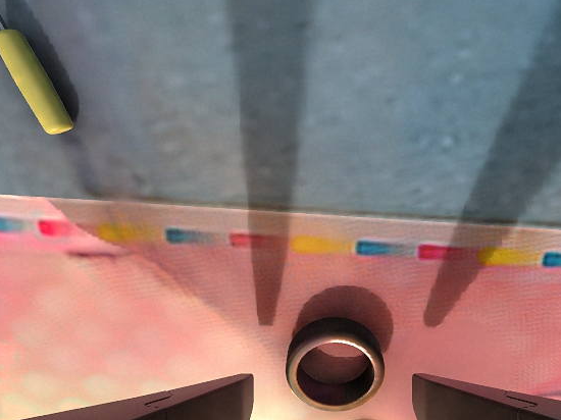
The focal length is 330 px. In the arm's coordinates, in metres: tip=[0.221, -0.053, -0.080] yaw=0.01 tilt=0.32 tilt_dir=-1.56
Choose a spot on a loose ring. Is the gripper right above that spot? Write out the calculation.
Loose ring: pixel (314, 398)
Where the gripper would land: (331, 358)
Error right in the picture ≈ -0.006 m
Error up in the picture ≈ -0.009 m
Picture right, in the arm's axes = (cos(yaw), sin(yaw)) = (cos(0.01), sin(0.01)) = (1.000, 0.010)
Picture up, in the arm's axes = (-sin(yaw), cos(yaw)) = (-0.010, 1.000)
Move = error right * picture right + error up * picture up = -0.006 * (1.000, 0.010) + (-0.009) * (-0.010, 1.000) = (-0.006, -0.009) m
New position = tip + move = (0.221, -0.053) + (-0.006, -0.009) = (0.215, -0.062) m
Distance to move = sqrt((-0.006)^2 + (-0.009)^2) = 0.011 m
Lined up (within 0.02 m)? 0.011 < 0.02, so yes
